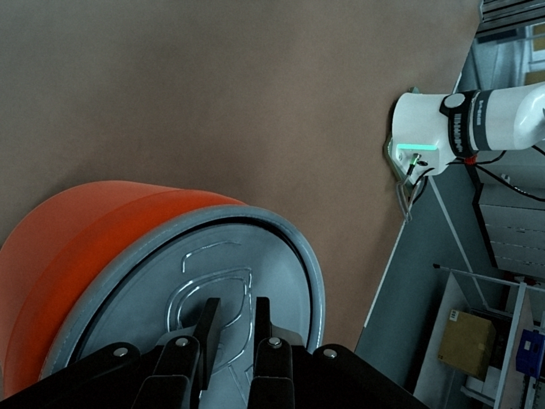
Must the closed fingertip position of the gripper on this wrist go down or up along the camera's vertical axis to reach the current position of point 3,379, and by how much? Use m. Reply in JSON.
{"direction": "down", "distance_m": 0.023}

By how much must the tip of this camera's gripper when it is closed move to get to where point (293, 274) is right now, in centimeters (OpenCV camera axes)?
(3.0, -0.9, 5.2)

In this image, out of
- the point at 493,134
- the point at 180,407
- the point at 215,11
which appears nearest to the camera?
the point at 180,407

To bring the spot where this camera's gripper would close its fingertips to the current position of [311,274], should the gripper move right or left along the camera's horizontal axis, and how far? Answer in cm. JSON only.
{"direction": "right", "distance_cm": 4.3}

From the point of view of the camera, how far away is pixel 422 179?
77.6 cm

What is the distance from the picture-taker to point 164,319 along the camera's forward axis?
0.477 feet

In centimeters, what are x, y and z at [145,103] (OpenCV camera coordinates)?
(-13.2, -10.5, 32.8)

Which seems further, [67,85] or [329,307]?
[329,307]

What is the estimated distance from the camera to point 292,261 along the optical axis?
0.670 feet

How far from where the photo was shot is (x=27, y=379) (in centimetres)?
12.5

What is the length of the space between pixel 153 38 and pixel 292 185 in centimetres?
27.1

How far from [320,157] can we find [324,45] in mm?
181

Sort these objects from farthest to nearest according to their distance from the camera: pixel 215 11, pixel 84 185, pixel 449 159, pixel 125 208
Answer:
pixel 449 159 > pixel 215 11 > pixel 84 185 > pixel 125 208

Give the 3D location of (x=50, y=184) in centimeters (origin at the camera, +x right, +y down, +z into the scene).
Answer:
(-19.5, -1.8, 27.9)

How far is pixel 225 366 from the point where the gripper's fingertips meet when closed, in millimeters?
38

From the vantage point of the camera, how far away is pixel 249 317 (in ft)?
0.596

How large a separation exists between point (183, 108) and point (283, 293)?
9.88 inches

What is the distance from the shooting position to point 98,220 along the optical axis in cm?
16.1

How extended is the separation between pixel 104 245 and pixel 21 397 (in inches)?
2.67

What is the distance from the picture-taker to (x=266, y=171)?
0.455 meters

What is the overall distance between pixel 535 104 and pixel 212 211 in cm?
61.5

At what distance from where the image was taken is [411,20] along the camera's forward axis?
712mm

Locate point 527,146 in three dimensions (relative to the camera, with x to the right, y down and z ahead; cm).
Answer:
(45.1, -10.3, 56.1)

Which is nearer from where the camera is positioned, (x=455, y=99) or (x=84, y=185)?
(x=84, y=185)

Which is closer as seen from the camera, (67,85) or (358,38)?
(67,85)

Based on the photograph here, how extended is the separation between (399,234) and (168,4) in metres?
0.692

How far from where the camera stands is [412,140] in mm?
652
